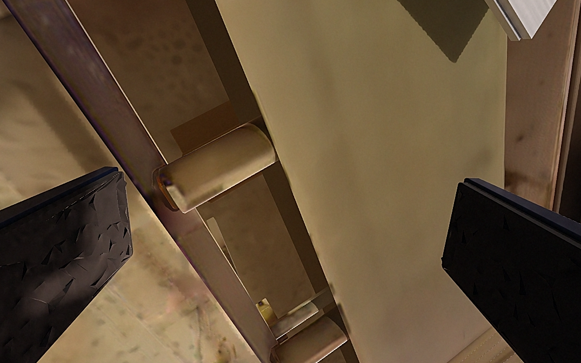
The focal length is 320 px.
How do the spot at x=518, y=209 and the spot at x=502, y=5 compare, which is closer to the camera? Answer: spot at x=518, y=209
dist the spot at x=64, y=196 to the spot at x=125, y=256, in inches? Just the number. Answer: 1.1
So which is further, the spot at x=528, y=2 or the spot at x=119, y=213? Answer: spot at x=528, y=2
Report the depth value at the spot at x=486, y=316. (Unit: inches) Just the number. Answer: 2.9
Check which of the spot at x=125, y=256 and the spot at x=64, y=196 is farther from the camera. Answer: spot at x=125, y=256
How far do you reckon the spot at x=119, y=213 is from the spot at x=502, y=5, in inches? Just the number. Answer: 16.6
